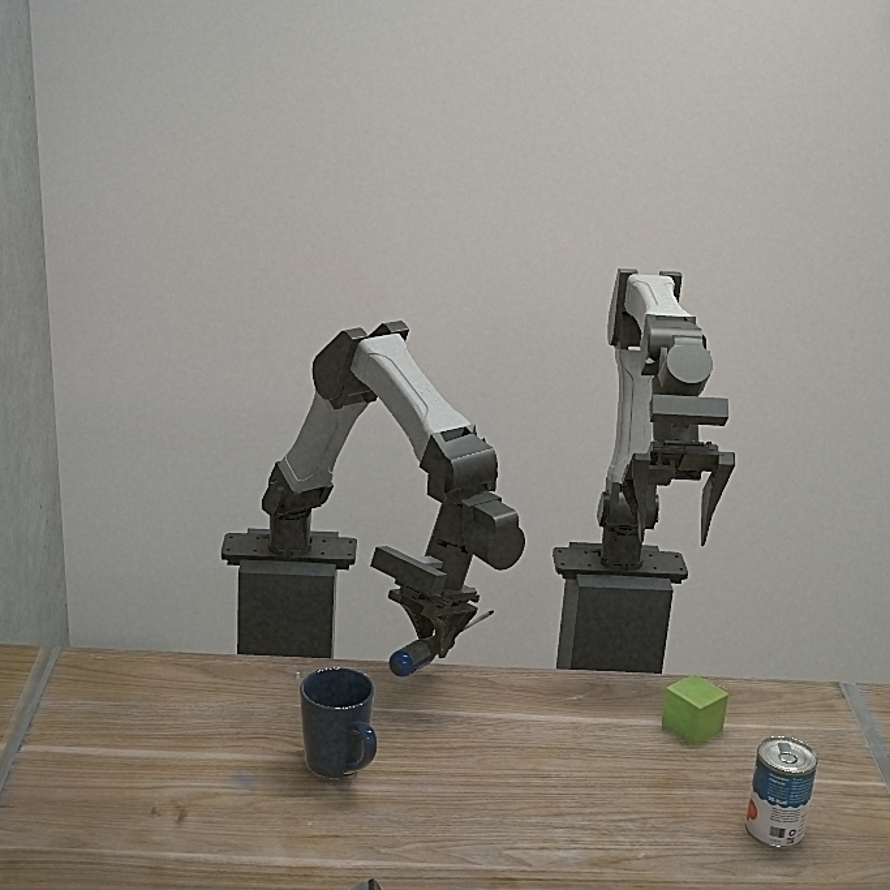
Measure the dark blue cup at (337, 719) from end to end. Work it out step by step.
Physical size ~ 12.4 cm
Endpoints: (336, 667), (339, 777)
Size in the image = sqrt((339 - 336)**2 + (777 - 667)**2) = 110 px
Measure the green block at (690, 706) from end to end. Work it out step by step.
Physical size ~ 8.4 cm
Endpoints: (666, 692), (723, 726)
Size in the image = sqrt((723 - 666)**2 + (726 - 692)**2) = 66 px
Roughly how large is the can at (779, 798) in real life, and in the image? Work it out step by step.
Physical size ~ 12.0 cm
Endpoints: (770, 846), (791, 737)
Size in the image = sqrt((791 - 770)**2 + (846 - 737)**2) = 111 px
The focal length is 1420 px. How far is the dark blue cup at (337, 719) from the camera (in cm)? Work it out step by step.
Depth = focal length * physical size / size in the image = 1420 * 12.4 / 110 = 160.1 cm
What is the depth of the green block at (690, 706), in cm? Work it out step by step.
Depth = focal length * physical size / size in the image = 1420 * 8.4 / 66 = 180.7 cm
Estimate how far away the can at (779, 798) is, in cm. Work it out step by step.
Depth = focal length * physical size / size in the image = 1420 * 12.0 / 111 = 153.5 cm
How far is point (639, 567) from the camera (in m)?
2.14
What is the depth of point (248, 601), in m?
2.08
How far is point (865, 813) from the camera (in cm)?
163.7
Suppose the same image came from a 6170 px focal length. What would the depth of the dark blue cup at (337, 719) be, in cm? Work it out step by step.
Depth = focal length * physical size / size in the image = 6170 * 12.4 / 110 = 695.5 cm
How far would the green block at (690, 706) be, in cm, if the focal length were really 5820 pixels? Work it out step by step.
Depth = focal length * physical size / size in the image = 5820 * 8.4 / 66 = 740.7 cm
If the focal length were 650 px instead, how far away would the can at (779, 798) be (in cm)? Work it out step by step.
Depth = focal length * physical size / size in the image = 650 * 12.0 / 111 = 70.3 cm
